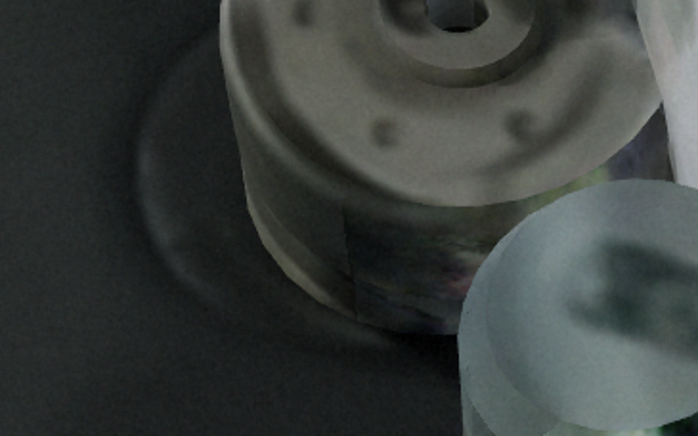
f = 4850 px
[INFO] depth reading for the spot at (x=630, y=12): 113.6 centimeters.
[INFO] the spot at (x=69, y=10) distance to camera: 122.2 centimeters.
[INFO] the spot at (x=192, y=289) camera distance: 117.9 centimeters.
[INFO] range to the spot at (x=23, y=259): 118.5 centimeters.
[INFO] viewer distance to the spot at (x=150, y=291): 118.0 centimeters.
